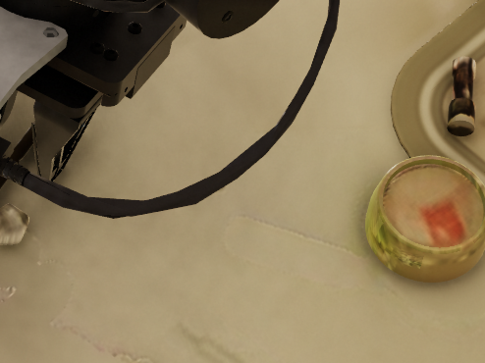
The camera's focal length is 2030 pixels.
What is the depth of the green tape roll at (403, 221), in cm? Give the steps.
True size ≈ 5.4 cm
Edges: (406, 277), (453, 159)
Apparent size = sqrt((453 - 406)^2 + (277 - 159)^2) = 127 px
Distance from the camera = focal length * true size / apparent size = 2030 * 5.4 / 127 = 86.3 cm
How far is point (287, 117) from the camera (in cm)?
74.3
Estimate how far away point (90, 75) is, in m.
0.77
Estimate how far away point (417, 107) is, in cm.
89.7
